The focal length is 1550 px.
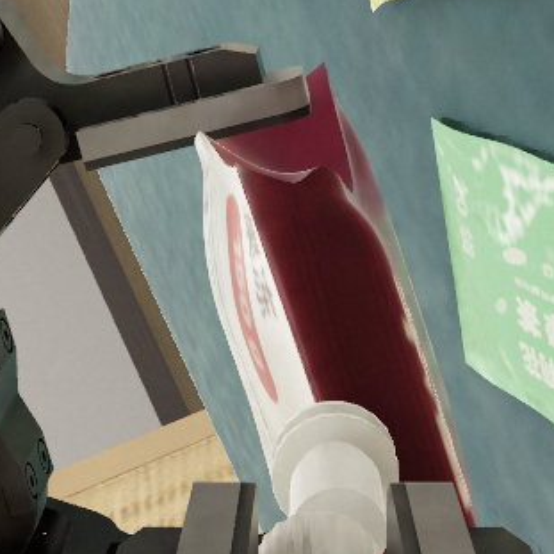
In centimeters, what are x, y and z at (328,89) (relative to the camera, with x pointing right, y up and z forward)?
(0.9, 3.4, 28.2)

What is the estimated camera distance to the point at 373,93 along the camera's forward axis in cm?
58.0

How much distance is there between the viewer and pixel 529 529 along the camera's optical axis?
0.584 m

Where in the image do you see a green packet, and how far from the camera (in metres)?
[488,214], 0.514 metres

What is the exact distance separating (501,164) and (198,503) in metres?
0.355

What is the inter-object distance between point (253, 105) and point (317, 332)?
0.160 ft

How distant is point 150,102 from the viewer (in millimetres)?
252

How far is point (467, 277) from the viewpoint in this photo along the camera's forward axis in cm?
54.8

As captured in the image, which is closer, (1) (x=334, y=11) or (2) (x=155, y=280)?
(1) (x=334, y=11)

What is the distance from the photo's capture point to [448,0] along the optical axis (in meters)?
0.502

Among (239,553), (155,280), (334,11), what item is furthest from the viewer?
(155,280)

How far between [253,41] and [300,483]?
504mm

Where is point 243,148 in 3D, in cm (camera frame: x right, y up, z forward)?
(-0.6, 2.2, 27.0)

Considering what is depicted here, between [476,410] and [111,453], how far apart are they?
1026 mm

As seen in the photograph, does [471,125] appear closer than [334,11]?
Yes

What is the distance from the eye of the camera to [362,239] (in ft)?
0.726

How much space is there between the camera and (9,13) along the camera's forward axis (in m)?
0.258

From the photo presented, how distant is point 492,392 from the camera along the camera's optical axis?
1.881 ft
